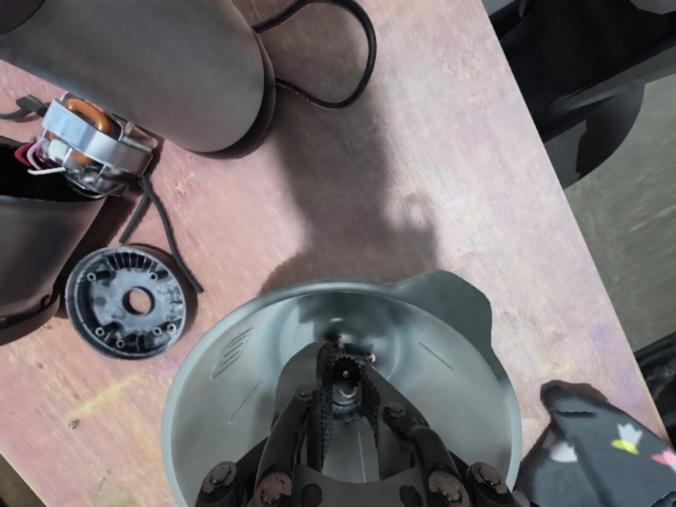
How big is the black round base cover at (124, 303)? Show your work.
True span ≈ 11.0 cm
Opposite edges: (65, 303), (195, 303)
Span in the image = 195 - 65 = 130 px
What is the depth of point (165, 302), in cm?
18.7
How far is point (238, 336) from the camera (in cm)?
12.3
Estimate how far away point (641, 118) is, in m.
0.816
